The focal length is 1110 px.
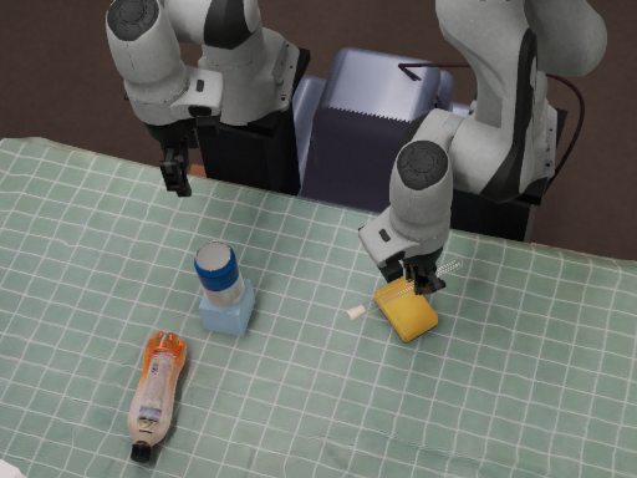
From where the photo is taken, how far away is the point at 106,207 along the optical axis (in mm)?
1969

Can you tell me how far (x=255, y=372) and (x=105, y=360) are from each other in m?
0.248

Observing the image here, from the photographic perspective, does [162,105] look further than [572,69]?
No

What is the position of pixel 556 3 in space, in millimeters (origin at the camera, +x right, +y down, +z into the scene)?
(340, -336, 1577)

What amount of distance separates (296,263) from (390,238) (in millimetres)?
333

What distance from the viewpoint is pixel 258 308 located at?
1842 mm

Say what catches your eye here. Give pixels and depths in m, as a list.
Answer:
- clear tube [392,294]: 1.754 m
- plastic bottle [166,356]: 1.733 m
- light blue cube [239,321]: 1.775 m

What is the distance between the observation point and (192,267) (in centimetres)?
189.2

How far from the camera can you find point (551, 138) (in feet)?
6.467

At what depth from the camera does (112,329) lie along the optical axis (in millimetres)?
1834

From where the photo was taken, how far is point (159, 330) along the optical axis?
1824 mm

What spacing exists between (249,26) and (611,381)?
31.24 inches

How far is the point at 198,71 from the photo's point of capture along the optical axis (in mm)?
1536

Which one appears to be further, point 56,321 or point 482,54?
point 56,321

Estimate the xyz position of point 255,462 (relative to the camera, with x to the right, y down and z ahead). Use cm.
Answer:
(-9.6, 34.2, 169.3)

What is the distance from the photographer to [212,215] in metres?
1.948

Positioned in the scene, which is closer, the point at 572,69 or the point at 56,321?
the point at 572,69

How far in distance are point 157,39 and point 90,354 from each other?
2.027ft
